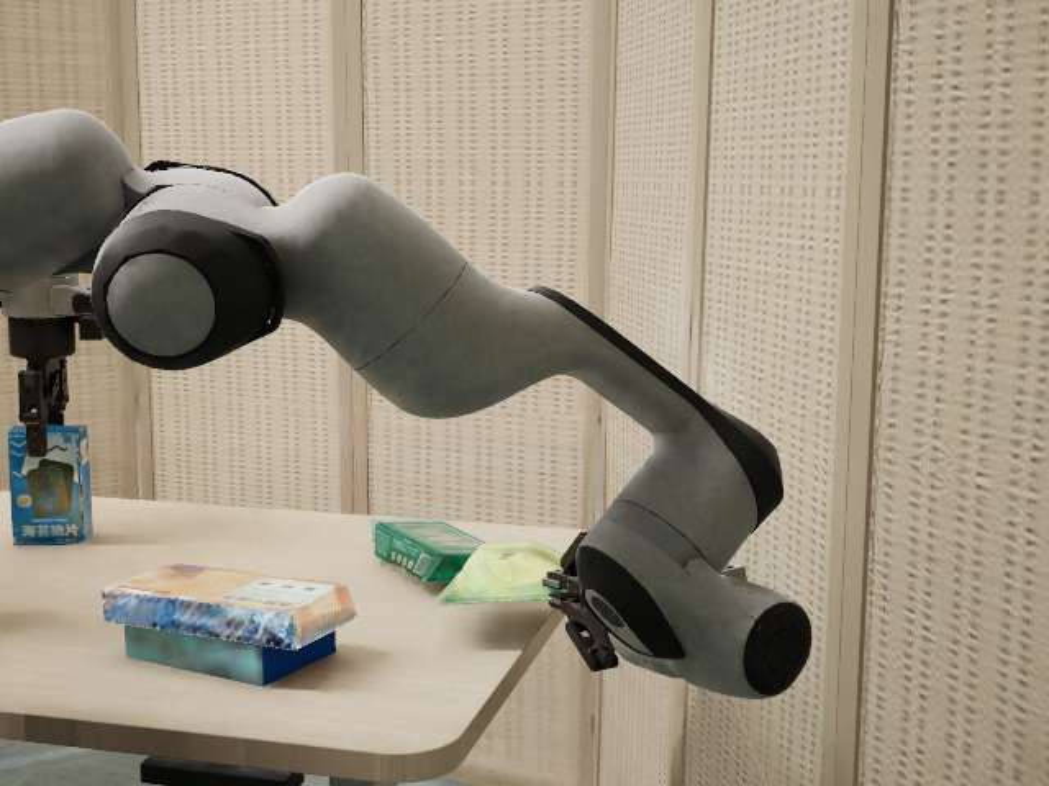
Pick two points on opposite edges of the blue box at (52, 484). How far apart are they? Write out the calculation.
Actual span ≈ 9.0 cm
Opposite edges: (9, 487), (89, 483)
Span in pixels = √((89 - 9)² + (487 - 483)²) = 80 px
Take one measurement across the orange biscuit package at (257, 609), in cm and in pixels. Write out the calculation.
Actual span ≈ 23.2 cm
Opposite edges: (101, 589), (350, 621)
Span in pixels = √((350 - 101)² + (621 - 589)²) = 251 px
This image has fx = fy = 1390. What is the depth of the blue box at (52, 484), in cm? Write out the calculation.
Distance from the camera = focal length × actual span / span in pixels = 1390 × 9.0 / 80 = 156.4 cm
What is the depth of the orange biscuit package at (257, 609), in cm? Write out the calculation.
Distance from the camera = focal length × actual span / span in pixels = 1390 × 23.2 / 251 = 128.5 cm
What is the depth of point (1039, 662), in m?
1.178
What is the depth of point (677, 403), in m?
1.018
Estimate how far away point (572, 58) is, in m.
2.310
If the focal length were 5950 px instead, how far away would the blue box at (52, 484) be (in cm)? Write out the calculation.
Distance from the camera = focal length × actual span / span in pixels = 5950 × 9.0 / 80 = 669.4 cm
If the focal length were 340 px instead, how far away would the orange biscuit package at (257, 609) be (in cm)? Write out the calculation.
Distance from the camera = focal length × actual span / span in pixels = 340 × 23.2 / 251 = 31.4 cm
